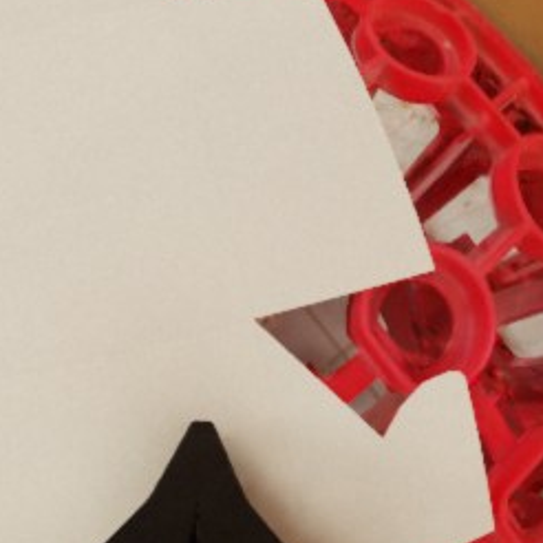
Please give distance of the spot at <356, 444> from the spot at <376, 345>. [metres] 0.026
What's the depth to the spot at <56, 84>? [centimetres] 13.2
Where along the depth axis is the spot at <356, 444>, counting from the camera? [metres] 0.119
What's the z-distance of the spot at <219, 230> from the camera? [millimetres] 128
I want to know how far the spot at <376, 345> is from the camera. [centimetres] 12.7
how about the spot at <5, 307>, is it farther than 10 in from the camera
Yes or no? No
